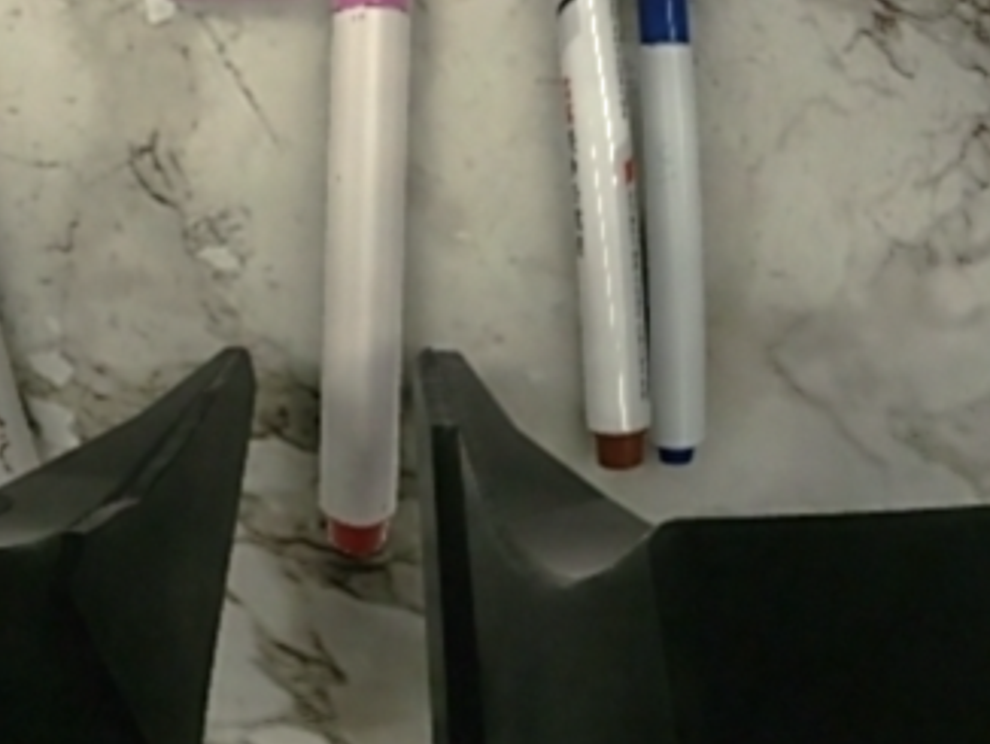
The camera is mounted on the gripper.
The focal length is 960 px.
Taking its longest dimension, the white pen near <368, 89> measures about nine centimetres.
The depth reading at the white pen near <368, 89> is fifteen centimetres.
